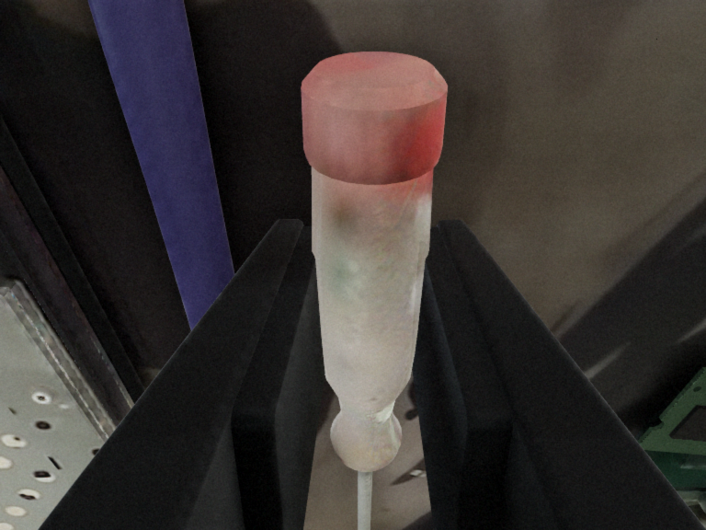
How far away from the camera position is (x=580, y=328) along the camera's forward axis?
109 millimetres

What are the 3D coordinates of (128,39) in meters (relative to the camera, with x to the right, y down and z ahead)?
(-0.030, -0.030, 0.064)

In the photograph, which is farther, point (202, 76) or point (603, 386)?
point (603, 386)

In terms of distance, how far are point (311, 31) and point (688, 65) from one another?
0.060 meters

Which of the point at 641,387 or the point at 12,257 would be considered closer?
the point at 12,257

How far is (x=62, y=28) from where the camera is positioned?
70mm

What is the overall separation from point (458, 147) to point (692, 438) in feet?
0.322

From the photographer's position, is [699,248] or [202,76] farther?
[699,248]

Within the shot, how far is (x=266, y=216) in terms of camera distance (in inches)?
3.54

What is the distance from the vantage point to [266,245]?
0.061 m

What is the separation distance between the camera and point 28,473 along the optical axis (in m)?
0.112

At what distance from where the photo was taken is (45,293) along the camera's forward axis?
0.081 m

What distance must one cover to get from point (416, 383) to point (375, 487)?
0.311 ft

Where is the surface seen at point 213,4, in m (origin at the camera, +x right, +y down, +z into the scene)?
(-0.020, -0.038, 0.069)

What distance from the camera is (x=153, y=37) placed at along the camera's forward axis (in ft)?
0.209

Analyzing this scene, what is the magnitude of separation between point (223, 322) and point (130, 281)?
0.211 ft

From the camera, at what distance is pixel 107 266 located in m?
0.095
